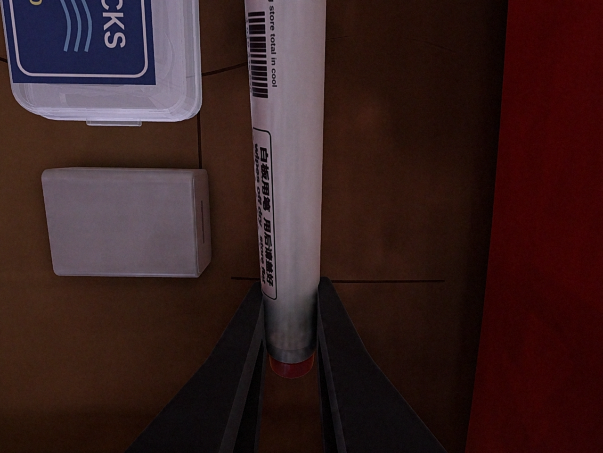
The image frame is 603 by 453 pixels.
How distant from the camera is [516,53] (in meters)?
0.107

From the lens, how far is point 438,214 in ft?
0.447

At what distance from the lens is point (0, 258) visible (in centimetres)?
13.6

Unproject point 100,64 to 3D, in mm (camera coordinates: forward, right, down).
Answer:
(103, -55, -44)

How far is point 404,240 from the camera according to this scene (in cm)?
13.8

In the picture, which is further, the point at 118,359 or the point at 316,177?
the point at 118,359

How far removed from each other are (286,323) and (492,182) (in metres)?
0.091

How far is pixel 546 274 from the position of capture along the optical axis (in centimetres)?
9.7

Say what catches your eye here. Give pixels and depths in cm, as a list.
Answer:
- white block (102,229): 11.4 cm
- red white marker (290,191): 8.0 cm

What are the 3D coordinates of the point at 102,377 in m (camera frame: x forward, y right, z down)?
(0.146, -0.077, 0.058)

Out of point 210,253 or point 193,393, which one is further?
point 210,253

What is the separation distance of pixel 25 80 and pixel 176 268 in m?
0.066

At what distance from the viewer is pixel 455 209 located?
136mm

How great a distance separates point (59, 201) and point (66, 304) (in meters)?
0.048

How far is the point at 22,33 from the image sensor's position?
0.333 feet

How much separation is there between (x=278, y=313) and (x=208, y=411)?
3.6 cm

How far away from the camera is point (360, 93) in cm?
12.8

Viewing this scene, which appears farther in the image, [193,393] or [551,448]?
[551,448]
